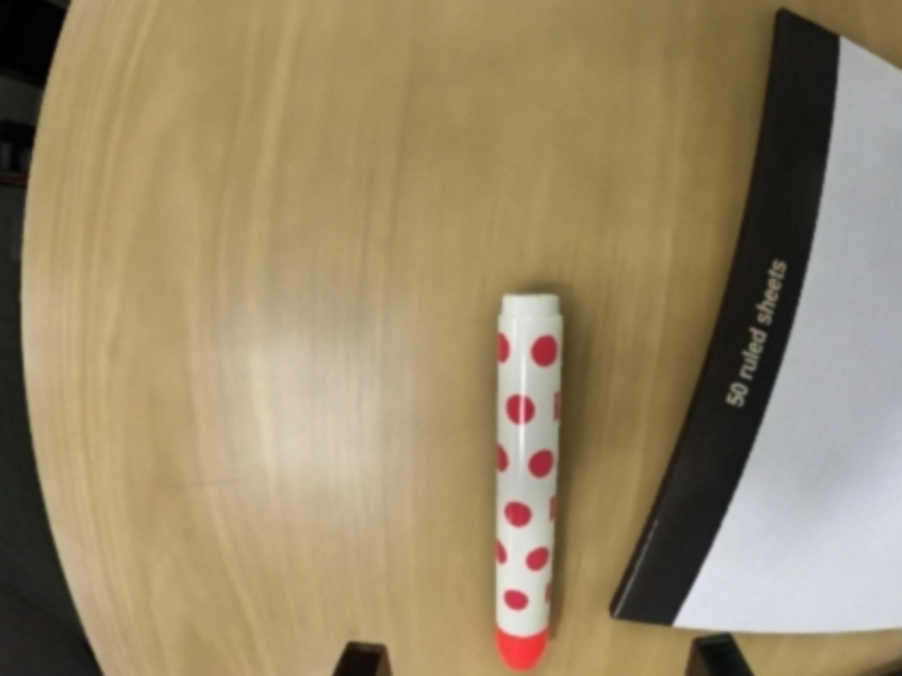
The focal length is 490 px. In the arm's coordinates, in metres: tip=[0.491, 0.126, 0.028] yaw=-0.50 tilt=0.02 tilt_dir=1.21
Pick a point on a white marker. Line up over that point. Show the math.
White marker: pixel (531, 520)
Spot straight below the gripper: (531, 539)
Gap right in the picture ≈ 0.000 m
Gap up in the picture ≈ 0.006 m
Picture right, in the arm's axes = (cos(yaw), sin(yaw)) = (cos(-0.50), sin(-0.50)) = (0.878, -0.479)
Picture up, in the arm's axes = (-sin(yaw), cos(yaw)) = (0.479, 0.878)
Move = gap right * picture right + gap up * picture up = 0.000 * (0.878, -0.479) + 0.006 * (0.479, 0.878) = (0.003, 0.005) m
Goal = tip + move = (0.491, 0.126) + (0.003, 0.005) = (0.494, 0.131) m
Distance to move = sqrt(0.003^2 + 0.005^2) = 0.006 m
Lined up before the move (within 0.02 m)? 0.006 < 0.02, so yes
